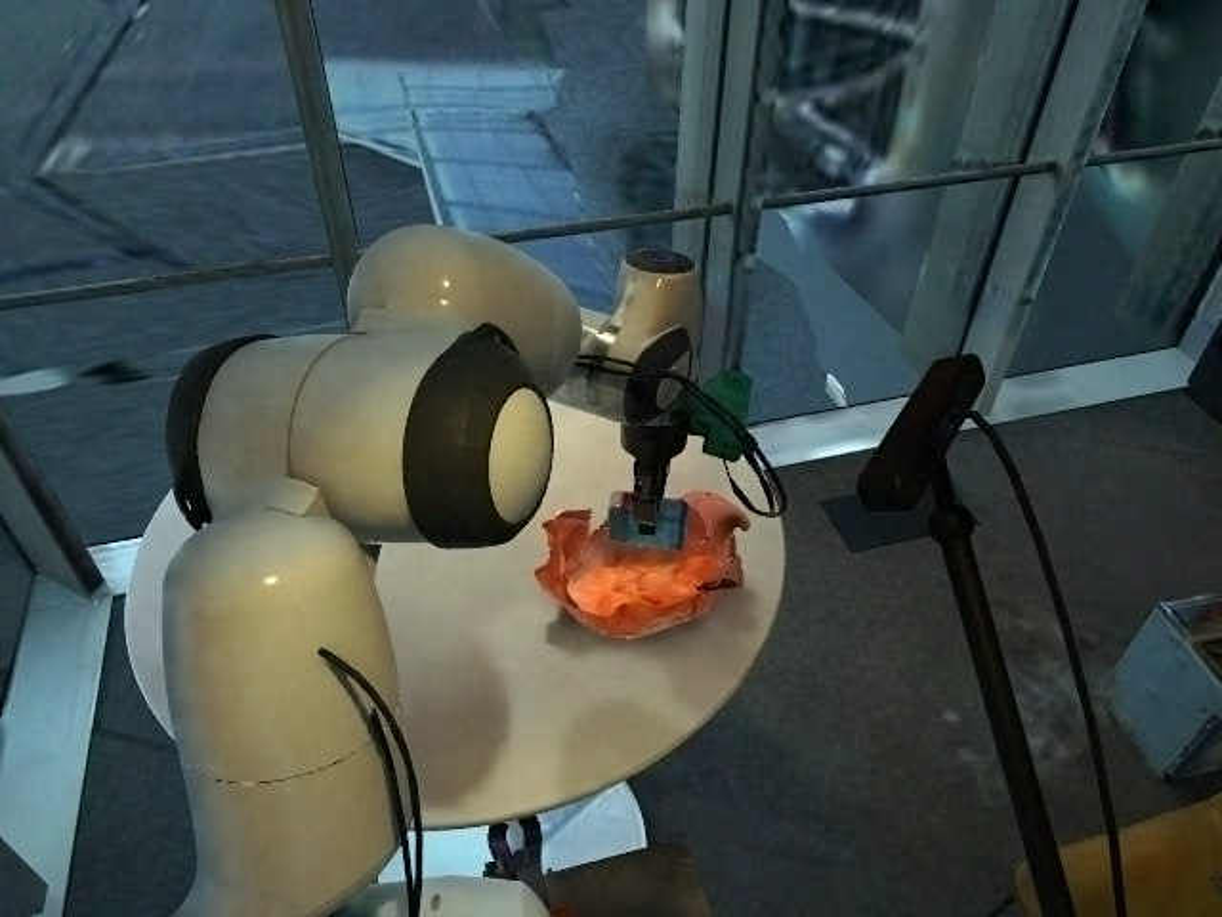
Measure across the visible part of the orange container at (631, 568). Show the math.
True size ≈ 25.1 cm
Opposite edges: (538, 583), (736, 552)
Size in the image = √((736 − 538)² + (583 − 552)²) = 200 px
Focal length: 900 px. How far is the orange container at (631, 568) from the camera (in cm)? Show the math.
Distance = focal length × true size / size in the image = 900 × 25.1 / 200 = 113.0 cm
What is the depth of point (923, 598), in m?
2.544
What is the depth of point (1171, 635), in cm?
204.4
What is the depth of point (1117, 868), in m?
0.560
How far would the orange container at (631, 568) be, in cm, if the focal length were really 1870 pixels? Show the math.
Distance = focal length × true size / size in the image = 1870 × 25.1 / 200 = 234.7 cm
